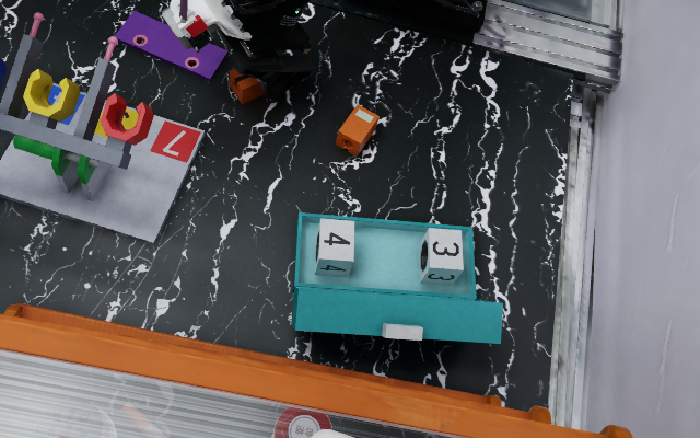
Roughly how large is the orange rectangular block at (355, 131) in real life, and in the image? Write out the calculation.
Real span ≈ 6.5 cm
Endpoints: (343, 149), (373, 106)
Span in pixels = √((373 - 343)² + (149 - 106)²) = 52 px
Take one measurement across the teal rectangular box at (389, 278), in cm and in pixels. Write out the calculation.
Real span ≈ 19.9 cm
Endpoints: (294, 271), (475, 286)
Span in pixels = √((475 - 294)² + (286 - 271)²) = 182 px
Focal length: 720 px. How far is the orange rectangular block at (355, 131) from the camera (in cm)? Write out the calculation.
Distance from the camera = focal length × real span / span in pixels = 720 × 6.5 / 52 = 90.0 cm
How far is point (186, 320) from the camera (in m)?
0.742
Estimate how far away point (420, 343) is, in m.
0.767
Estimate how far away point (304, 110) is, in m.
0.876
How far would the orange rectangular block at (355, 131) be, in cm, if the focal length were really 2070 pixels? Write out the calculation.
Distance from the camera = focal length × real span / span in pixels = 2070 × 6.5 / 52 = 258.8 cm
